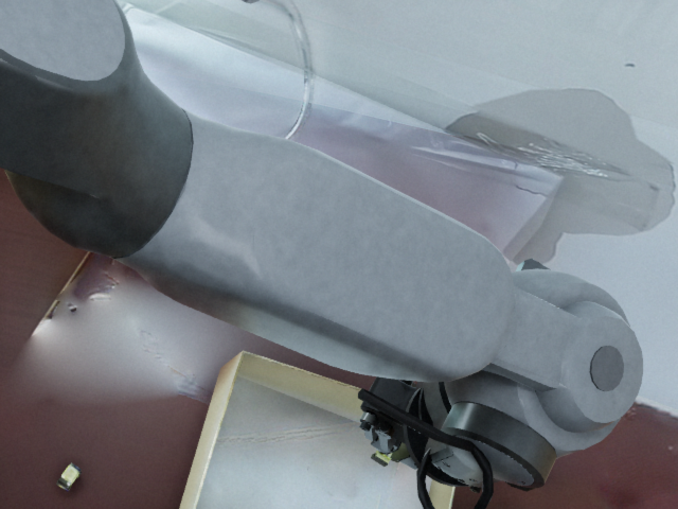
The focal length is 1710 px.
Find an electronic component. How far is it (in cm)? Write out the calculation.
Position in the image: (72, 469)
Endpoints: (61, 487), (76, 466)
Size in the image = sqrt((76 - 61)^2 + (487 - 466)^2) = 26 px
Physical size: about 1.7 cm
Depth = focal length * physical size / size in the image = 1710 * 1.7 / 26 = 111.8 cm
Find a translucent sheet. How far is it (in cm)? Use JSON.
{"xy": [256, 87], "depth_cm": 105.5}
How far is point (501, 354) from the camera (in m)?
0.79
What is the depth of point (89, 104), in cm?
63.2
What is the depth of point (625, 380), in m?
0.83
